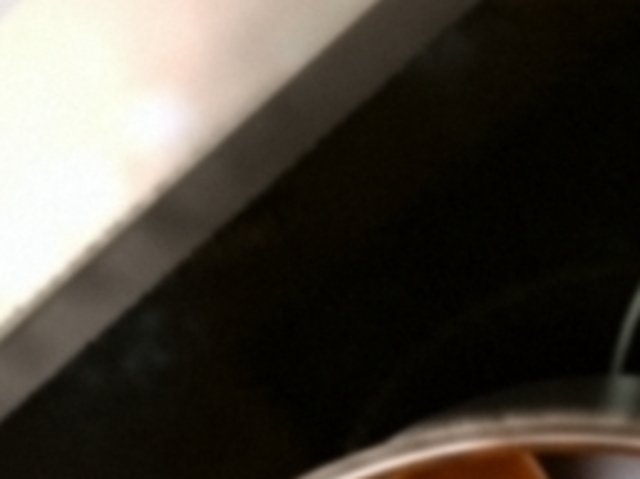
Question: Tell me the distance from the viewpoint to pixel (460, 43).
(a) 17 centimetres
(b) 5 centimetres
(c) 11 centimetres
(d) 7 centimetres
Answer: (a) 17 centimetres

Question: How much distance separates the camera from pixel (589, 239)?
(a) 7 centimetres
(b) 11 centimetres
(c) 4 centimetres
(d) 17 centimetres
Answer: (d) 17 centimetres

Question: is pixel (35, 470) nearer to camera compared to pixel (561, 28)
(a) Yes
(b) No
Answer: (b) No

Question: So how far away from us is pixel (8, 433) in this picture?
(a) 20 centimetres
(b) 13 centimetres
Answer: (a) 20 centimetres

